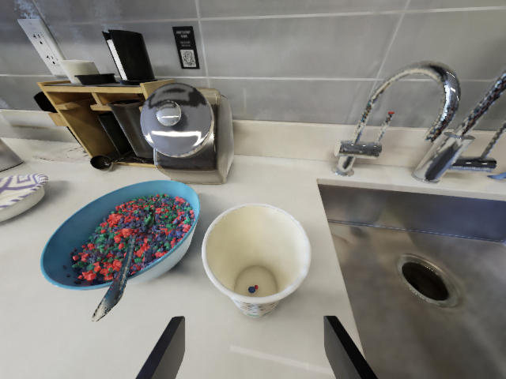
How far do the arm's fingertips sit from the blue bowl @ (70, 228), in centimeters? Answer: 27.2 cm
How far do the arm's fingertips sit from the spoon, in centimeters? Answer: 11.7 cm
How far do the arm's fingertips sit from the patterned paper cup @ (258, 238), in centimeters? Answer: 9.8 cm
How far do the arm's fingertips sit from the surface at (23, 358), in centimeters? Answer: 25.5 cm
How far do the arm's fingertips sit from the surface at (227, 258), in centimeters? Answer: 8.7 cm
